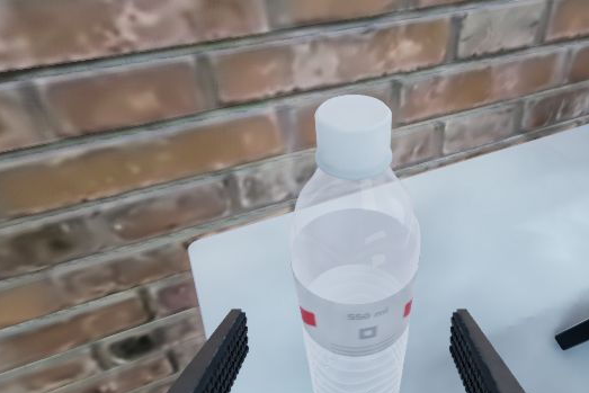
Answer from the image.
So is the surface at 546,367 left of the fingers, or right of them? Right.
Q: lateral offset of the surface at 390,53 from the end effector's fingertips. 0.037 metres to the right.
Which ways, and how much each, should the gripper shift so its fingertips land on the surface at 410,57? 0.058 metres to the right; 0.154 metres up; 0.249 metres forward.
Find how much the surface at 546,367 is above or below the end effector axis, per the wrist camera. 0.095 metres down.
Along the line the hand is pointing, how far ahead of the fingertips does the surface at 546,367 lie? About 0.100 metres.
Where along the depth axis is the surface at 390,53, counting from the camera? About 0.405 metres.
